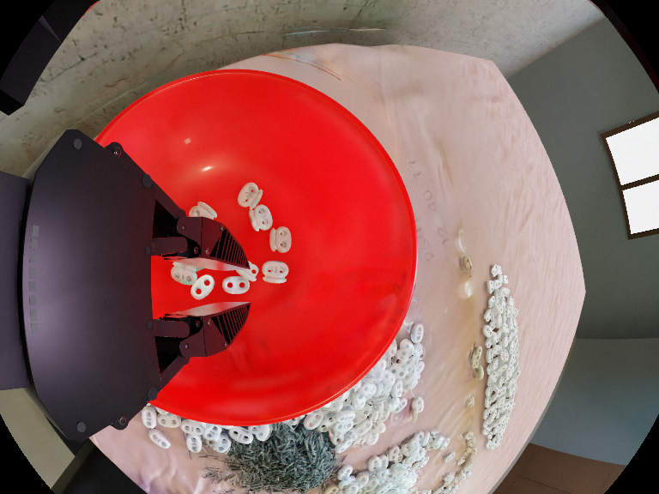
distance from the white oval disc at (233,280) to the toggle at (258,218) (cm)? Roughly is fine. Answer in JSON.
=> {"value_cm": 6}
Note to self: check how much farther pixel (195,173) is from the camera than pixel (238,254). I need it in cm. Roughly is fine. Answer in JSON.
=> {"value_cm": 3}
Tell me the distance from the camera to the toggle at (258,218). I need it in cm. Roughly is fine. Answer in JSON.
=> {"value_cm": 21}
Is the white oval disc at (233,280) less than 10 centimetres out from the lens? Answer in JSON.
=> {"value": false}
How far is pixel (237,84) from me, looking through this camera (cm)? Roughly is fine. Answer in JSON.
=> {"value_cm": 17}
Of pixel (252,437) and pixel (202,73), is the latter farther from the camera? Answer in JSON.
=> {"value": false}
